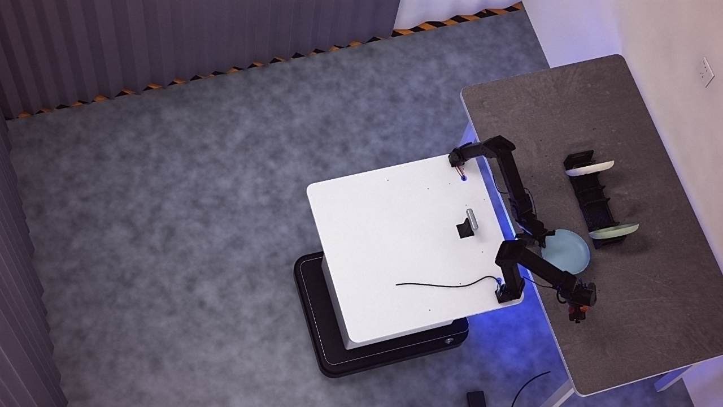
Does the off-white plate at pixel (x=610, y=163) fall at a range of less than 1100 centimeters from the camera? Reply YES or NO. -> YES
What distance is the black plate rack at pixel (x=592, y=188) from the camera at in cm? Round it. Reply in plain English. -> Close to 464 centimeters.
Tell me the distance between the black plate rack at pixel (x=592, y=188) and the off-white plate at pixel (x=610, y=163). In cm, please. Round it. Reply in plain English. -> It's about 13 centimeters.
